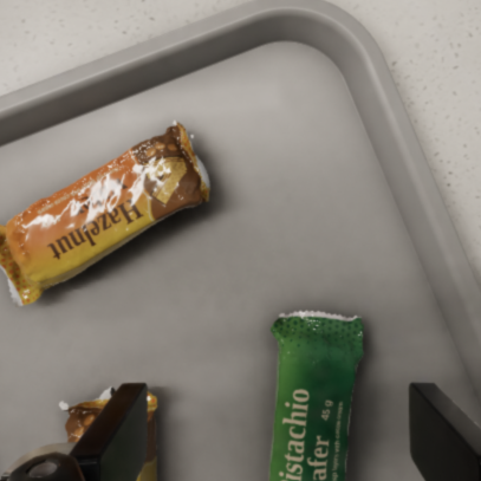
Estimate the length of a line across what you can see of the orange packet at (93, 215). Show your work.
Real size ≈ 11.8 cm
Edge pixels: (1, 268), (197, 156)
Apparent size = √((197 - 1)² + (268 - 156)²) = 226 px
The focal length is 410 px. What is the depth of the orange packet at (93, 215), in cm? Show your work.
Depth = focal length · real size / apparent size = 410 · 11.8 / 226 = 21.4 cm
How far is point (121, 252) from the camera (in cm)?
23.4
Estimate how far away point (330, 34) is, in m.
0.231
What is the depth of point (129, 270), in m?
0.234
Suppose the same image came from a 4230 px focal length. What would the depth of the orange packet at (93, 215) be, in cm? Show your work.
Depth = focal length · real size / apparent size = 4230 · 11.8 / 226 = 220.9 cm
